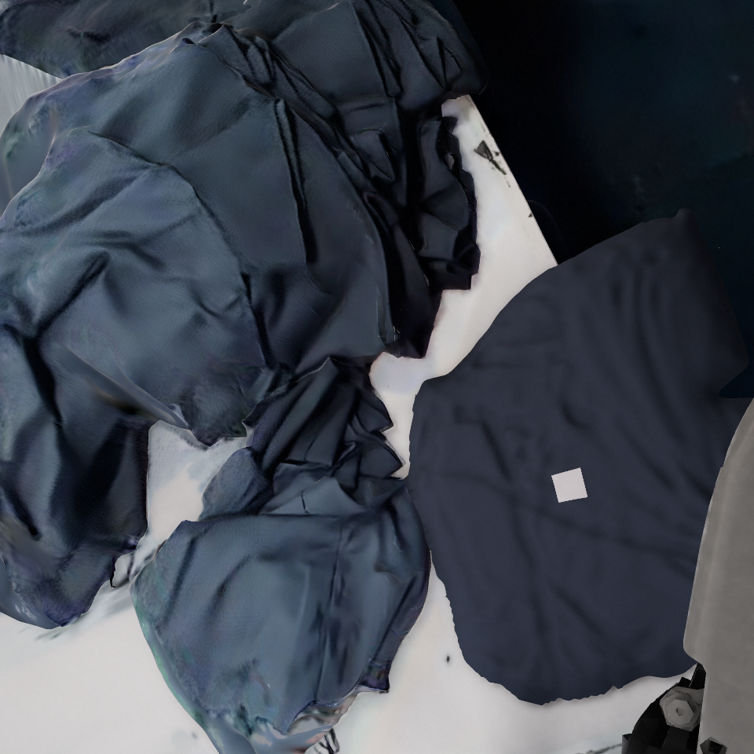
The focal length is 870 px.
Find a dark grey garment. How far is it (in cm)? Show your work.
Position in the image: (594, 356)
Opposite edges: (529, 282), (664, 677)
Size in pixels = √((664 − 529)² + (677 − 282)²) = 417 px
Real size ≈ 42.4 cm
Distance from the camera = focal length × real size ÷ size in pixels = 870 × 42.4 ÷ 417 = 88.5 cm
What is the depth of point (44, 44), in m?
1.427
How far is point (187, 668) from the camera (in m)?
1.004
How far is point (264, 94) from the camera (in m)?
0.997
